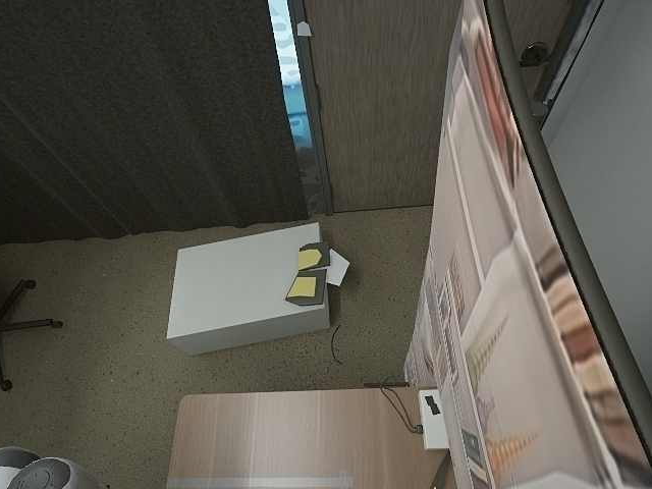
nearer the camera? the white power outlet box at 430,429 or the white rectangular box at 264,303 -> the white power outlet box
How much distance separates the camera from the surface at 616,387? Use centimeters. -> ~28.9 centimeters
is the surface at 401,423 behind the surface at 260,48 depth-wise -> no
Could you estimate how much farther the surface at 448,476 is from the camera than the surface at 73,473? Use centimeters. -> ~43.1 centimeters
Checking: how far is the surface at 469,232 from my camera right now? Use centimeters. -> ~59.1 centimeters
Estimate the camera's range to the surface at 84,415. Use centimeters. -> ~206.7 centimeters
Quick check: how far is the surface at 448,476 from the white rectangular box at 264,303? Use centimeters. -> ~115.9 centimeters
